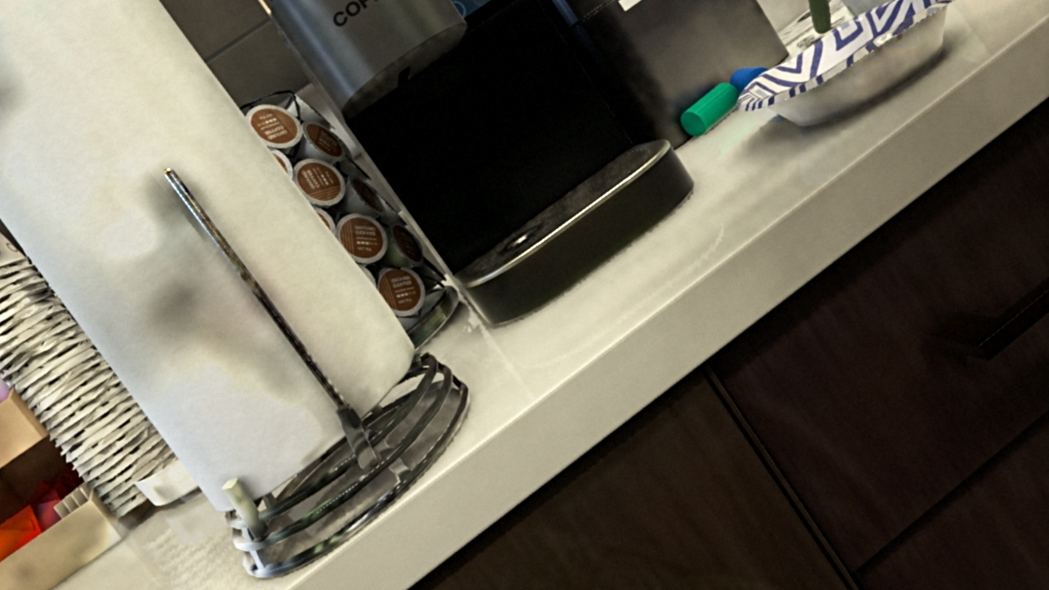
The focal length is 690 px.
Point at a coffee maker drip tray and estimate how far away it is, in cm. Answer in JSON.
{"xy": [597, 215], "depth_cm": 50.5}
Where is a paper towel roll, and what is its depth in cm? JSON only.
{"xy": [44, 106], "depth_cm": 33.7}
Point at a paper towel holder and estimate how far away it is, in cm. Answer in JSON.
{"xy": [241, 525], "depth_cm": 37.5}
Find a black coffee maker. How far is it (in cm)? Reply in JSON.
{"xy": [464, 78], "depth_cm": 60.9}
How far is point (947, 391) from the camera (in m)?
0.41
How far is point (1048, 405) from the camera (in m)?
0.42
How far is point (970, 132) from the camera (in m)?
0.39
